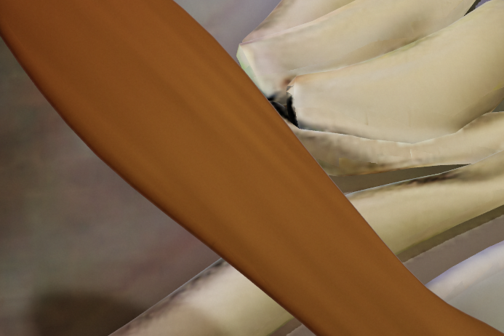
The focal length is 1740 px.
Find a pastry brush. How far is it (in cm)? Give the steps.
Position in the image: (86, 36)
Endpoints: (162, 211), (271, 103)
Span in pixels = sqrt((271 - 162)^2 + (211 - 103)^2) = 153 px
Actual span ≈ 2.2 cm
Distance = focal length * actual span / span in pixels = 1740 * 2.2 / 153 = 25.0 cm
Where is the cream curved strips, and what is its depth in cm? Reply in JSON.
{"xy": [369, 89], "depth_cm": 35.1}
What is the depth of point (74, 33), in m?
0.238
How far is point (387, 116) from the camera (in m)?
0.350
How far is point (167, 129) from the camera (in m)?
0.241
